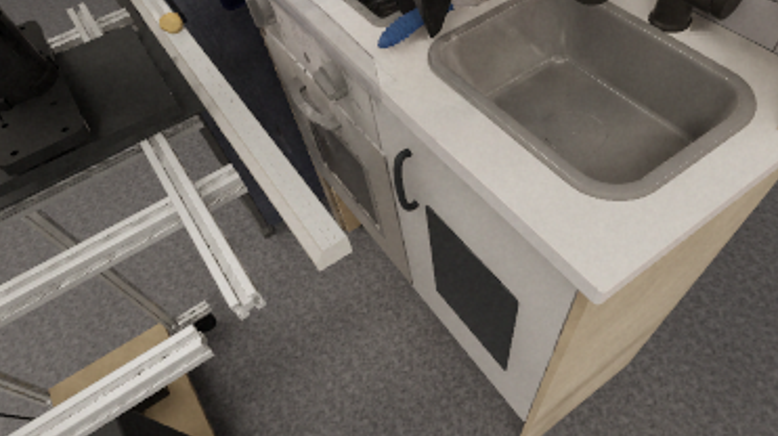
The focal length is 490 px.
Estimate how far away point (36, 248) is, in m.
1.194
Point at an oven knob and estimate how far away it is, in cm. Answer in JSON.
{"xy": [336, 86], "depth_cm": 52.0}
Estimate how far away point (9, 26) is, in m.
0.386
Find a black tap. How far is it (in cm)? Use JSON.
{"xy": [728, 5], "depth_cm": 38.7}
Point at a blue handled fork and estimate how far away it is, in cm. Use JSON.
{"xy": [403, 30], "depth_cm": 44.8}
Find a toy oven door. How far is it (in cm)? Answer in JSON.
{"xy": [372, 187], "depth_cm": 66.9}
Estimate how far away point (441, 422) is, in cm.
89.6
